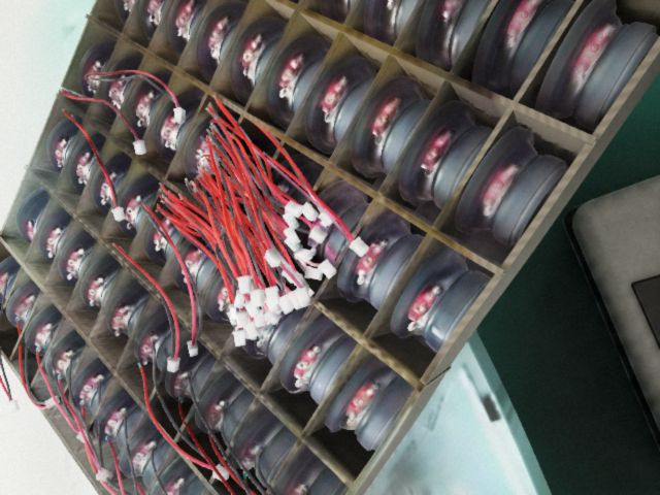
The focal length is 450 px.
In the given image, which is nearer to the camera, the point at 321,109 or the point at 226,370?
the point at 321,109

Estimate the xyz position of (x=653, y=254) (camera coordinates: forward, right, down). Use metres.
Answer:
(0.648, 0.461, 0.010)

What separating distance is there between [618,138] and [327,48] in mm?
801

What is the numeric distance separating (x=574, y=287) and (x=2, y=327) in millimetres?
883

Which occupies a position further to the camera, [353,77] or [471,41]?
[353,77]

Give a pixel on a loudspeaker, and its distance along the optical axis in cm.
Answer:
(41, 339), 32.8 cm

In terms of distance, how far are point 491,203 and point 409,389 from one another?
9.5 centimetres

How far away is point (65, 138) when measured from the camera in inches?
12.96

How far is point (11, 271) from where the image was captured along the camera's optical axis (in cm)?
35.9

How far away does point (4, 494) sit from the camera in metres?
0.43

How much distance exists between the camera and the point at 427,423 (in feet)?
0.83

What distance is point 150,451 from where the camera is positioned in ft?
0.91

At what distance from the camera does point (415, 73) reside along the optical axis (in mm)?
221

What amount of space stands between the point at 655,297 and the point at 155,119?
684 mm

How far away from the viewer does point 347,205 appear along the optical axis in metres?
0.23

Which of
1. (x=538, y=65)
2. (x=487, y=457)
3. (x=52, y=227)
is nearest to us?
(x=538, y=65)

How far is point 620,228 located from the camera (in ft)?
2.19

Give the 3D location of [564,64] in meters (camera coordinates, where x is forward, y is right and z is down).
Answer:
(0.180, 0.093, -0.073)
